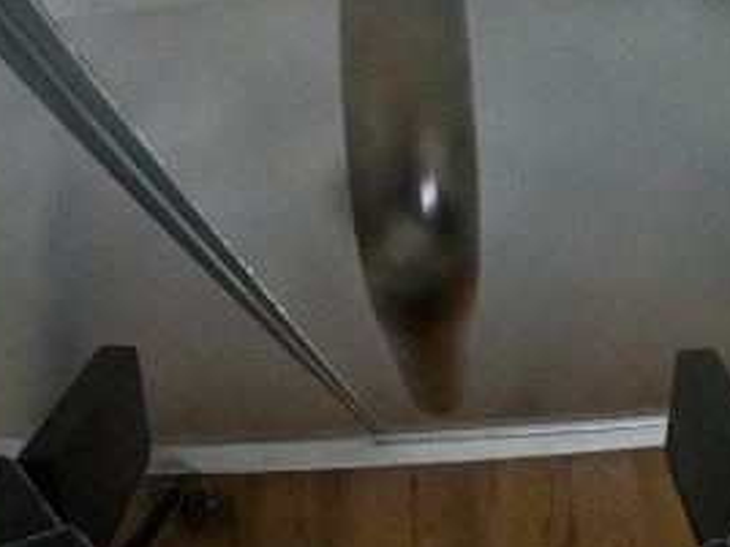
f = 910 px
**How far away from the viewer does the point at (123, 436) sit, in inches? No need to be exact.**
5in

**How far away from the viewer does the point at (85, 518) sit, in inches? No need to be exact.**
5in

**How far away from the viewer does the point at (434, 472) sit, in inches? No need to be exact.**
48in

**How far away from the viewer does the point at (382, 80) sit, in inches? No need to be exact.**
5in

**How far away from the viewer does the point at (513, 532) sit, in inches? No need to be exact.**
47in

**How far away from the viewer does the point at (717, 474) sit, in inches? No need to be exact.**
4in

